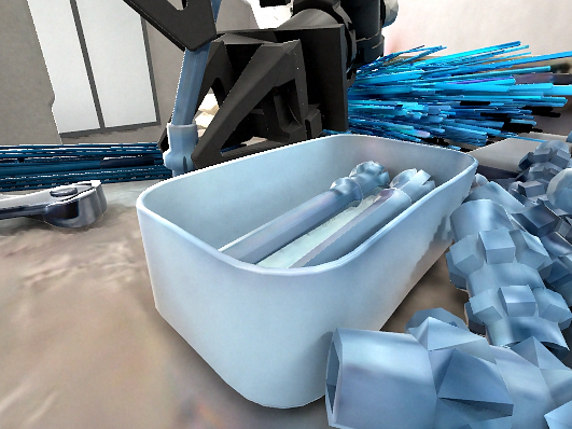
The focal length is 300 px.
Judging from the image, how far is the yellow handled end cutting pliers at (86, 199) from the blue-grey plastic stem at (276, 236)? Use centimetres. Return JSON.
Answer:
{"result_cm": 9.8}
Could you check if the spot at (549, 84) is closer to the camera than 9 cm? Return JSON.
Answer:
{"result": false}
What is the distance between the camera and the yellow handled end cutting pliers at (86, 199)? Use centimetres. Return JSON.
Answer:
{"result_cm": 13.3}
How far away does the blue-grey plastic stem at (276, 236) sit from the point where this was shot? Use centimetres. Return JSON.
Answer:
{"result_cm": 9.1}
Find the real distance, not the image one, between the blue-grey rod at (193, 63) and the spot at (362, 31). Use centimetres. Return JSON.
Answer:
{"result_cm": 18.3}
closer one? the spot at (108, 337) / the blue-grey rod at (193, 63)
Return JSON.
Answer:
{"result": "spot at (108, 337)"}
